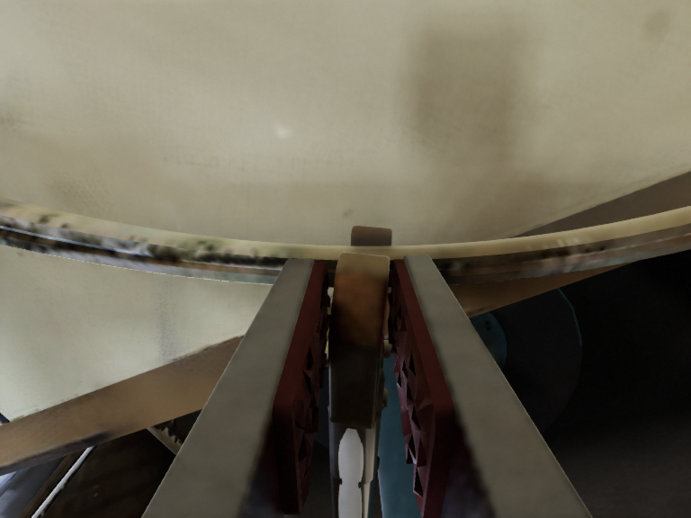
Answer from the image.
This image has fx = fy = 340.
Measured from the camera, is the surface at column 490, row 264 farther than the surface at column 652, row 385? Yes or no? No.
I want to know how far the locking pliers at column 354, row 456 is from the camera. 7.8 centimetres.
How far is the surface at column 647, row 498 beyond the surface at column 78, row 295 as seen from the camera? 99.3 centimetres.
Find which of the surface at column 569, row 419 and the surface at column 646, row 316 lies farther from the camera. The surface at column 569, row 419.
